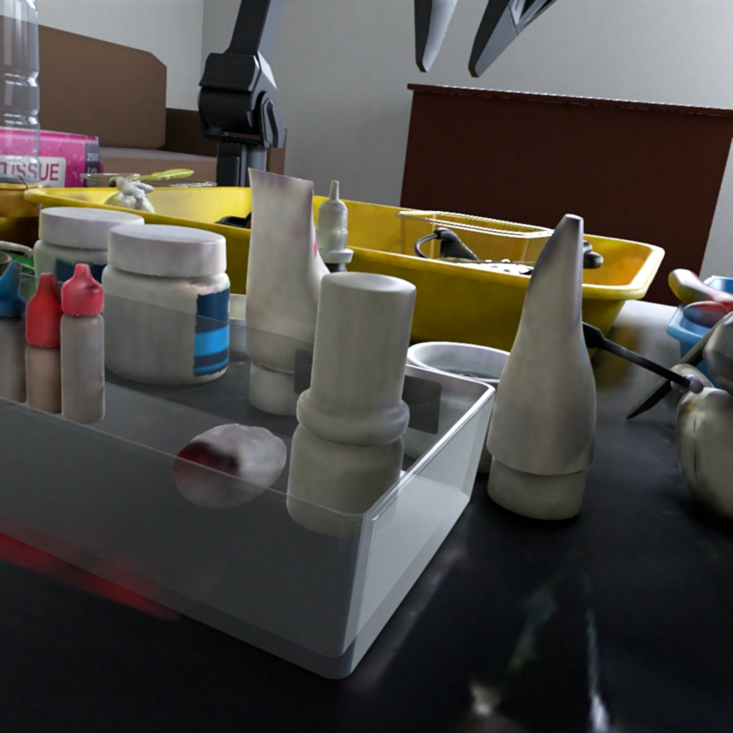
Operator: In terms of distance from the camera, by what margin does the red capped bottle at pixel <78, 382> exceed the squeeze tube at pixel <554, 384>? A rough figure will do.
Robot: 0.03 m
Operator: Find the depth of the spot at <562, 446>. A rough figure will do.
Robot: 0.19 m
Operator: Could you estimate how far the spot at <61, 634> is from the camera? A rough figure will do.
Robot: 0.13 m
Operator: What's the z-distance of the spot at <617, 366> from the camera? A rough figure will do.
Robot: 0.37 m
